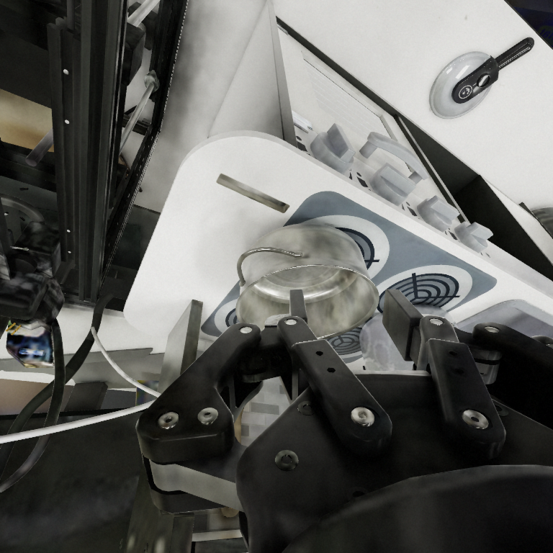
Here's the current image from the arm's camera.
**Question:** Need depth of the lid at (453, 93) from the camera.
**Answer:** 645 mm

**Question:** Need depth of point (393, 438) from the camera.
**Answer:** 72 mm

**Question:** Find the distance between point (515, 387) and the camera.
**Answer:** 112 mm

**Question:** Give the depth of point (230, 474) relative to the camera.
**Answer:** 71 mm

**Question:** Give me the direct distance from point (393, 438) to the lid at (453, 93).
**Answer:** 797 mm

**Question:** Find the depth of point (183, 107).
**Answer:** 665 mm

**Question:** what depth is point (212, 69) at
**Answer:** 611 mm

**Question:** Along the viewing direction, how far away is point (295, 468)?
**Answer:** 65 mm

